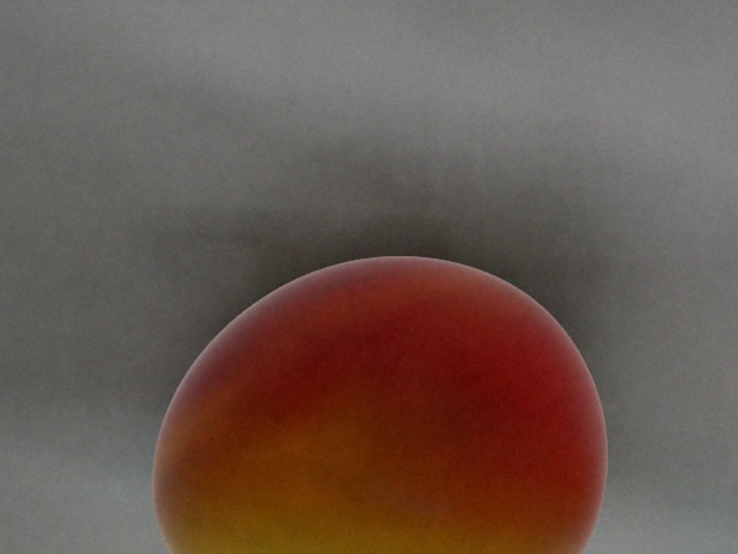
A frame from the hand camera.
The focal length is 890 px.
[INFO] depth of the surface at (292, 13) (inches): 6
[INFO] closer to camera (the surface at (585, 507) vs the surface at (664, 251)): surface at (585, 507)
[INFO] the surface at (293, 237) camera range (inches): 7
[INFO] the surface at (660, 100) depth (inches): 6
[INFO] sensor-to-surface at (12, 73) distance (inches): 6
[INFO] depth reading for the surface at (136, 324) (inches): 7
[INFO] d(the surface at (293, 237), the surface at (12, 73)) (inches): 2
